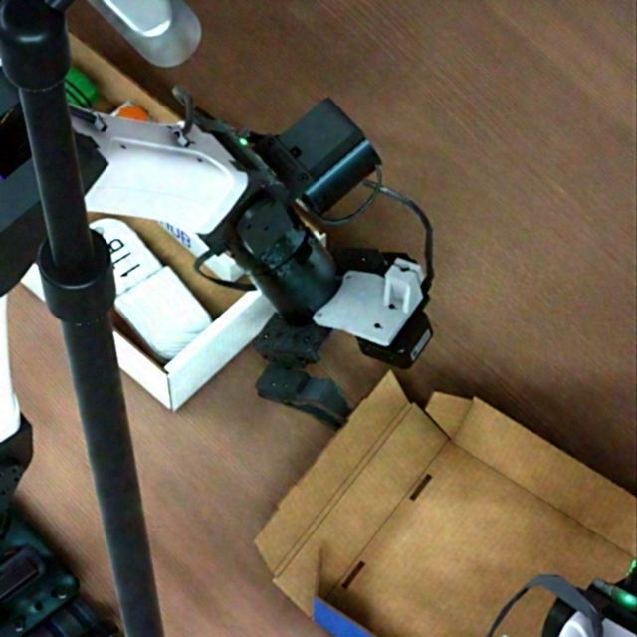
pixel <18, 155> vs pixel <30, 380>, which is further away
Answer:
I'd go with pixel <30, 380>.
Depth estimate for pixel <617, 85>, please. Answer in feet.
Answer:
6.4 ft from the camera.
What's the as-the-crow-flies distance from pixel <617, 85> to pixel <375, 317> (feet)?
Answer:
Around 1.3 ft, point to point.
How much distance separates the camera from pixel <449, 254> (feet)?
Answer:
The camera is 6.1 ft from pixel <449, 254>.
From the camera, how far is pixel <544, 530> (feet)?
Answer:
Its depth is about 5.7 ft.
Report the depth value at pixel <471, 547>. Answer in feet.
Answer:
I'd say 5.7 ft.
